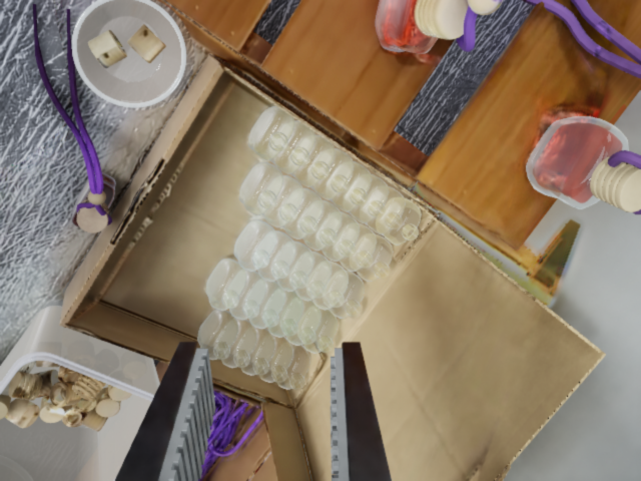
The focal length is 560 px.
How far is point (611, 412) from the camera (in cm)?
28.5
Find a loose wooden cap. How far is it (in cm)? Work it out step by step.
Pixel: (21, 386)
Endpoints: (23, 398), (27, 372)
Size in the image = √((27 − 23)² + (398 − 372)²) = 26 px
Physical size ≈ 1.9 cm
Depth = focal length × physical size ÷ size in the image = 560 × 1.9 ÷ 26 = 40.9 cm
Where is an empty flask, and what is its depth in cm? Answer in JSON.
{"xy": [274, 131], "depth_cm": 39.1}
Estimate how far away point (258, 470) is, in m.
0.490
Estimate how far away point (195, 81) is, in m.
0.390
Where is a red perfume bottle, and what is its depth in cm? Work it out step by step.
Pixel: (554, 161)
Endpoints: (553, 197), (599, 118)
Size in the image = √((599 − 553)² + (197 − 118)²) = 91 px
Physical size ≈ 3.8 cm
Depth = focal length × physical size ÷ size in the image = 560 × 3.8 ÷ 91 = 23.4 cm
